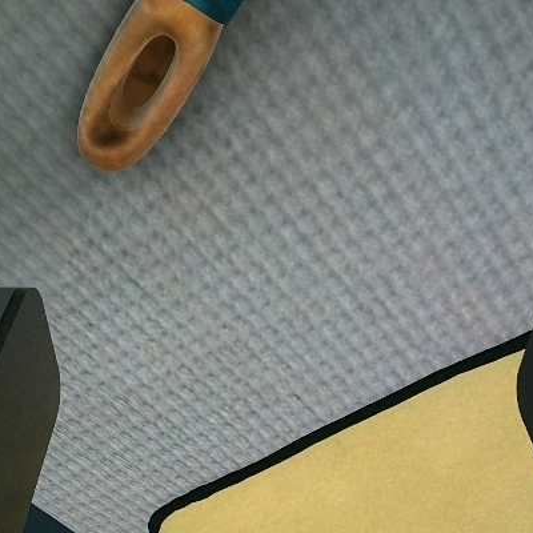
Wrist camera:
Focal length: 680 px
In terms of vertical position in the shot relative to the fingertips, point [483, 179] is further up.
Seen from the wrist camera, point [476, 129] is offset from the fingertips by 76 mm right.
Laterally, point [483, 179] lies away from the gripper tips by 83 mm right.
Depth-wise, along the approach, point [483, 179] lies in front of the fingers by 160 mm.
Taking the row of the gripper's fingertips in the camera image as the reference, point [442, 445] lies below it.
